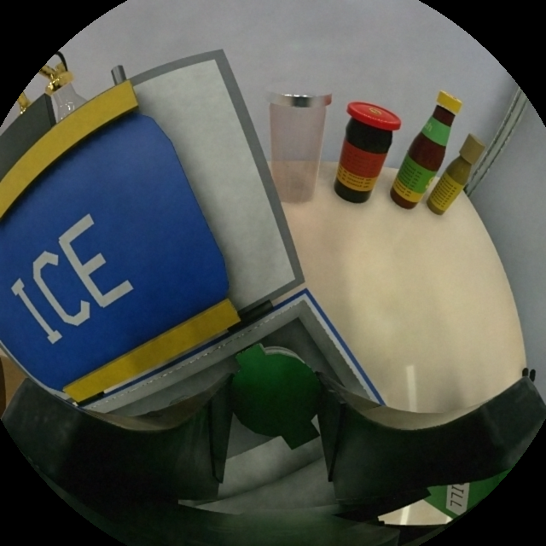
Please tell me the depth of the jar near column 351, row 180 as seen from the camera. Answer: 24.8 cm
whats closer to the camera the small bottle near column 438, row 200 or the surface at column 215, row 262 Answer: the surface at column 215, row 262
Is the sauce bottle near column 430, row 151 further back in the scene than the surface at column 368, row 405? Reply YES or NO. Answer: YES
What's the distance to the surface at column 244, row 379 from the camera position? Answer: 10.0 cm
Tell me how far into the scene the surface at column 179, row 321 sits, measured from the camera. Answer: 9.6 cm
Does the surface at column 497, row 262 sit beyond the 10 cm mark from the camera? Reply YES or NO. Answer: YES
